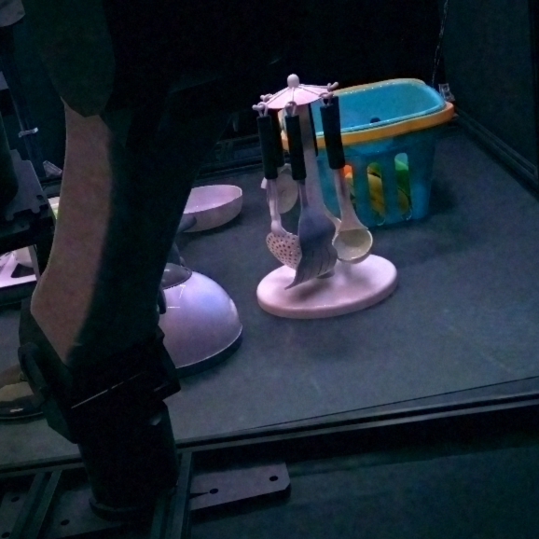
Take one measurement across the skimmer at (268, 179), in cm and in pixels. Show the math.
Real size ≈ 14.5 cm
Opposite edges: (257, 124), (287, 266)
Apparent size = √((287 − 257)² + (266 − 124)²) = 145 px
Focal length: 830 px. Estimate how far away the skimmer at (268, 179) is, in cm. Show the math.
Depth = focal length × real size ÷ apparent size = 830 × 14.5 ÷ 145 = 83.0 cm
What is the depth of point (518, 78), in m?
1.030
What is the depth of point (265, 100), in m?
0.785
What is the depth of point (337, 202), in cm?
94.8
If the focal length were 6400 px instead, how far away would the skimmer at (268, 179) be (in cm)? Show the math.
Depth = focal length × real size ÷ apparent size = 6400 × 14.5 ÷ 145 = 640.0 cm
